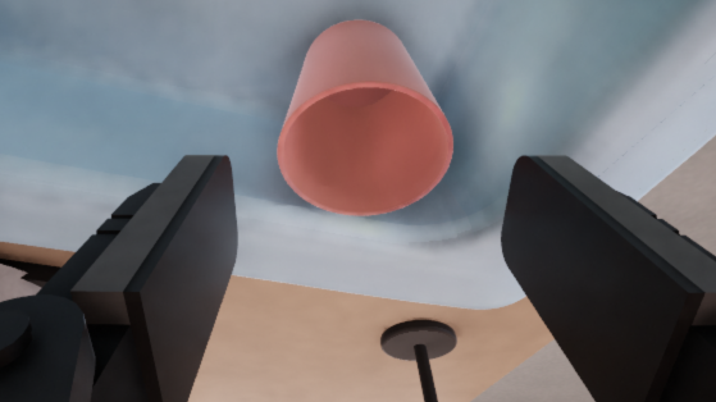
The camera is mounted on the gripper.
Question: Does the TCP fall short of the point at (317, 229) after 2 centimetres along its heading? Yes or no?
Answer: yes

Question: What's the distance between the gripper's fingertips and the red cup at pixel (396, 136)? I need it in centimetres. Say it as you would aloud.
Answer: six centimetres

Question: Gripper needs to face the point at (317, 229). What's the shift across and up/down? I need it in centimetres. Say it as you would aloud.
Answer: left one centimetre / down three centimetres

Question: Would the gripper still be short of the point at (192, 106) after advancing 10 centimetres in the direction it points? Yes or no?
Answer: no

